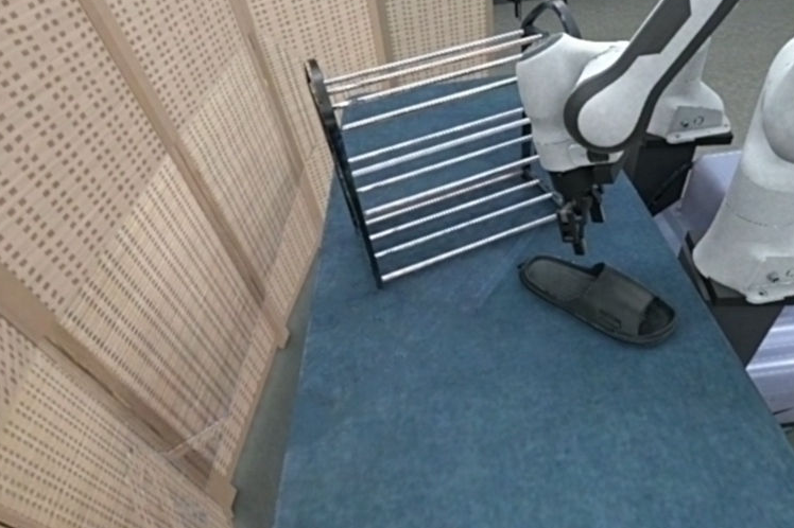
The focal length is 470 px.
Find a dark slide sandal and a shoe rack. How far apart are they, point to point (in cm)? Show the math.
Dark slide sandal: pixel (572, 287), depth: about 86.2 cm
Shoe rack: pixel (357, 215), depth: about 79.4 cm
Offset across the image: about 40.1 cm
Depth offset = 86.2 - 79.4 = 6.8 cm
Straight-line distance = sqrt(offset across the image^2 + depth offset^2) = sqrt(40.1^2 + 6.8^2) = 40.7 cm
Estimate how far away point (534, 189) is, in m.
1.10
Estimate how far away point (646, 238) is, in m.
0.96
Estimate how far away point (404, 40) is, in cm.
189.2
